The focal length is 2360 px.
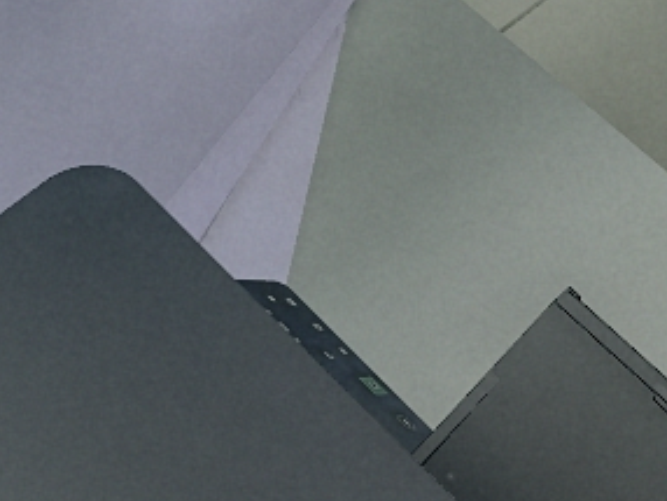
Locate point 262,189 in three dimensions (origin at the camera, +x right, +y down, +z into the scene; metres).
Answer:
(-0.033, -0.028, 1.084)

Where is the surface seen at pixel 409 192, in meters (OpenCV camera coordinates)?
(0.035, -0.027, 1.077)

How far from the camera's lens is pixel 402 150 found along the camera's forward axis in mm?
1090

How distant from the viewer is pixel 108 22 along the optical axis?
44.97 inches

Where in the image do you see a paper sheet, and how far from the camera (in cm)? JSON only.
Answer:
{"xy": [271, 234], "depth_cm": 107.1}

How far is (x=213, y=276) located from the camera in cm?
76.6

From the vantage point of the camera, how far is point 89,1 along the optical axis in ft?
3.775

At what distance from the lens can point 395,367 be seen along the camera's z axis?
102.9cm

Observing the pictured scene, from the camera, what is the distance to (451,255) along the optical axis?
105.7cm

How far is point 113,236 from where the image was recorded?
77.9cm

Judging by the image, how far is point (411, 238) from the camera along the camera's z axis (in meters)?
1.064
